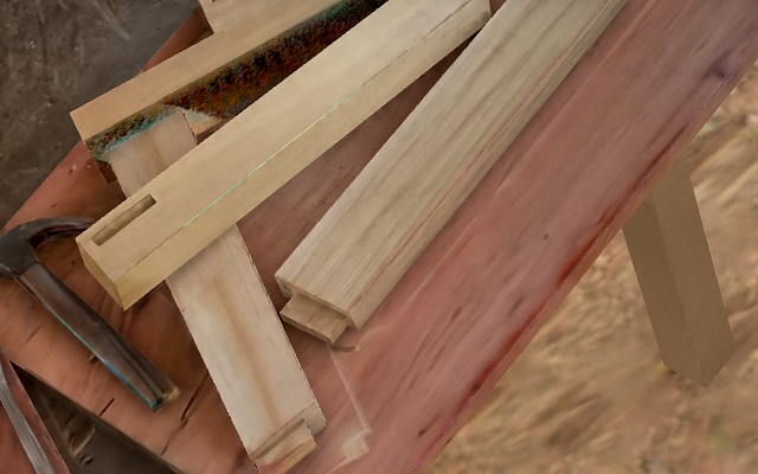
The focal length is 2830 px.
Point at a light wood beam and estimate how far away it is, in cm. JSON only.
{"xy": [258, 414], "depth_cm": 245.8}
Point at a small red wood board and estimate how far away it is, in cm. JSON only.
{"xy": [57, 462], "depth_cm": 250.9}
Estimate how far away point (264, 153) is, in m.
2.554
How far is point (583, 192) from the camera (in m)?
2.551
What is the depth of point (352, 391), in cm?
249.7
